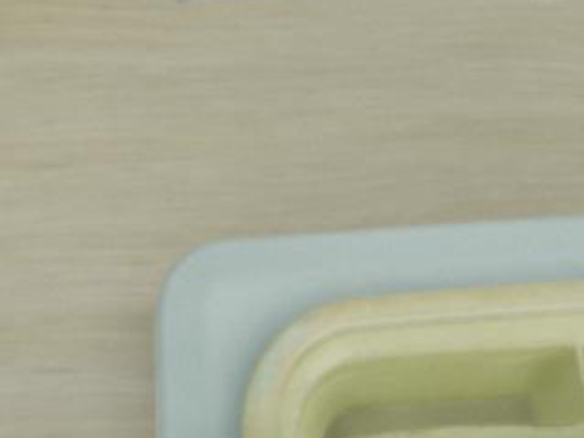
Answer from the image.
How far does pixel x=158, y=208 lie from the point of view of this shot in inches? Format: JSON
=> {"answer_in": 12.8}
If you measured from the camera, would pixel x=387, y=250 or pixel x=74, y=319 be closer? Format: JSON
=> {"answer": "pixel x=387, y=250"}
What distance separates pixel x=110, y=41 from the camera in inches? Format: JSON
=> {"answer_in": 13.6}
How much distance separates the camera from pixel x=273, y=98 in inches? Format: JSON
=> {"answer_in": 13.3}
